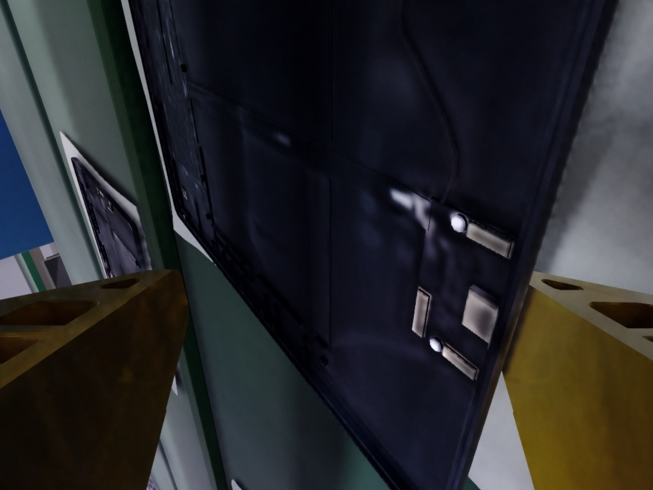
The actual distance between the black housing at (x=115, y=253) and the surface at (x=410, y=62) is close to 50.1 cm.
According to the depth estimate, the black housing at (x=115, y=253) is 49.6 cm from the camera.
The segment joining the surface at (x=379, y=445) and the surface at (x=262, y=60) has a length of 12.4 cm.
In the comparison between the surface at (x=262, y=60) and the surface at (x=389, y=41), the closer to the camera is the surface at (x=389, y=41).
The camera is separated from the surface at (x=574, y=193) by 9.7 cm.
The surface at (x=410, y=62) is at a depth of 7.5 cm.
